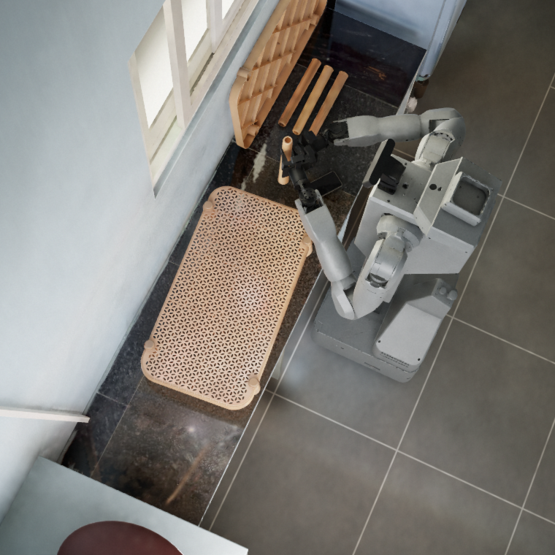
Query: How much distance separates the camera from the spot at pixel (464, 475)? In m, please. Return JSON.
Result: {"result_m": 4.17}
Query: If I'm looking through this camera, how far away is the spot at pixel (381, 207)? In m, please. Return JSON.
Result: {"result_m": 3.11}
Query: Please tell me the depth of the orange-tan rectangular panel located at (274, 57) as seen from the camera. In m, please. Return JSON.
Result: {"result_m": 3.91}
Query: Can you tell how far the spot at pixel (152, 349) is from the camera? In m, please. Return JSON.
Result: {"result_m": 3.54}
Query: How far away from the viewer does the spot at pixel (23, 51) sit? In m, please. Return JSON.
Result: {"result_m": 1.87}
